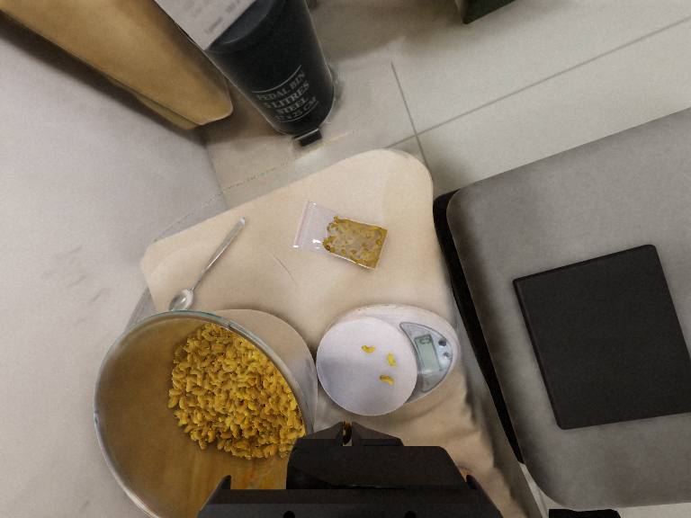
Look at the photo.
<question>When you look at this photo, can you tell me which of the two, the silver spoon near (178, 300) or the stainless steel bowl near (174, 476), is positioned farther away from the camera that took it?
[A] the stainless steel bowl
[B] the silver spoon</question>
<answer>B</answer>
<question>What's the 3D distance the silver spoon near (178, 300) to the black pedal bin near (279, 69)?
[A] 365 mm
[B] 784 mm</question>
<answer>A</answer>
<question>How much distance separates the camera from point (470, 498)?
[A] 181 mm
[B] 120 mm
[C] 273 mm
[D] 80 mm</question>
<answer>D</answer>
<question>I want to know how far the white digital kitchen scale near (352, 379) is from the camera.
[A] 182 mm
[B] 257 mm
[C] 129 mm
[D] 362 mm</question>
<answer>B</answer>
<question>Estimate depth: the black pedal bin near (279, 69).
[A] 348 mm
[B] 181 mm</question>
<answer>A</answer>
